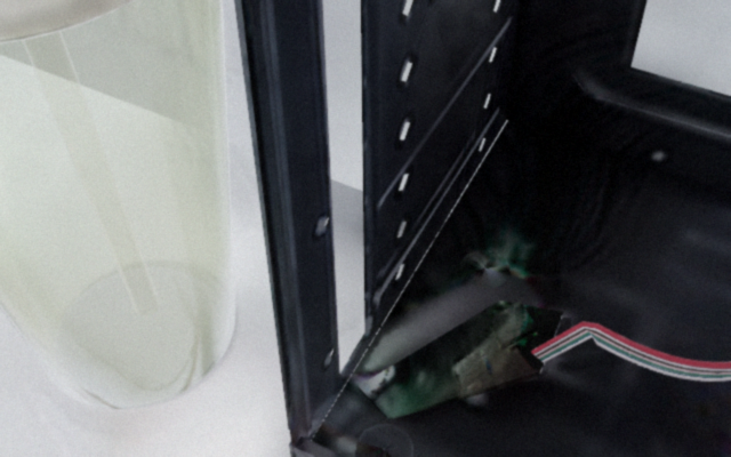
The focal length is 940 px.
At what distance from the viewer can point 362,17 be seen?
0.714 feet

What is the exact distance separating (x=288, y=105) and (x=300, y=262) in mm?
48

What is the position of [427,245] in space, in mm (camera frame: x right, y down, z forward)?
(22, 6, 333)

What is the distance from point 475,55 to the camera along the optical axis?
30.5cm

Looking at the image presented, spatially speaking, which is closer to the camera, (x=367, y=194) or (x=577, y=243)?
(x=367, y=194)

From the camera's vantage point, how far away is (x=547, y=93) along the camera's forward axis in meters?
0.360

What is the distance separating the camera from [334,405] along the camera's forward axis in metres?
0.294

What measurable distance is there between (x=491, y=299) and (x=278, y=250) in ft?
0.413

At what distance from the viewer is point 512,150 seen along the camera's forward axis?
14.59 inches

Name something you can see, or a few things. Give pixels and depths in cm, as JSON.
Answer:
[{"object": "small circuit board", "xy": [479, 355], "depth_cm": 29.8}]

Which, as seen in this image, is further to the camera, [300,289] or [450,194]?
[450,194]

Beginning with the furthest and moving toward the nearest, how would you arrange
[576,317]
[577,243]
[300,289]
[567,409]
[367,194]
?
[577,243]
[576,317]
[567,409]
[367,194]
[300,289]

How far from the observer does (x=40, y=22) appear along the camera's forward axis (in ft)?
0.579

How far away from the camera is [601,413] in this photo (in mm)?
291

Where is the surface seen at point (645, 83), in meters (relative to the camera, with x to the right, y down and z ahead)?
(0.100, -0.052, 0.335)

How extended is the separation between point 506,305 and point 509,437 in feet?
0.150

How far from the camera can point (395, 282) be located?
31.2 cm
